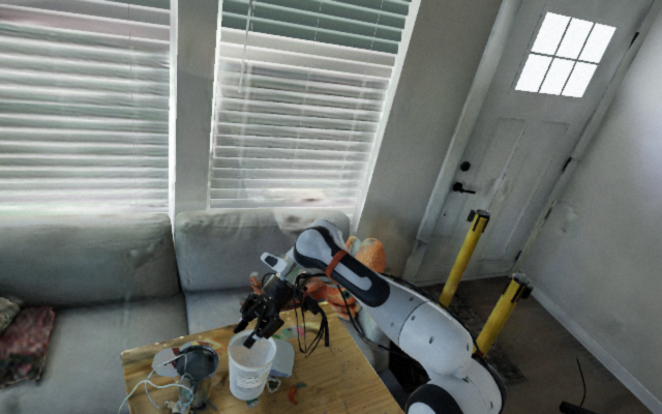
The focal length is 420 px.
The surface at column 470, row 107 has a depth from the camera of 2.30 metres.
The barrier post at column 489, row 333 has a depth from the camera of 1.77 metres.
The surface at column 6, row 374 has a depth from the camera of 1.45 metres.
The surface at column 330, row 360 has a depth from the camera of 1.18 metres.
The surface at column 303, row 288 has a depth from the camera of 1.04 metres.
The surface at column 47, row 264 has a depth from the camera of 1.67 metres.
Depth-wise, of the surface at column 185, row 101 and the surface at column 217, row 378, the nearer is the surface at column 217, row 378.
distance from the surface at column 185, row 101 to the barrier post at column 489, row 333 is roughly 1.60 metres
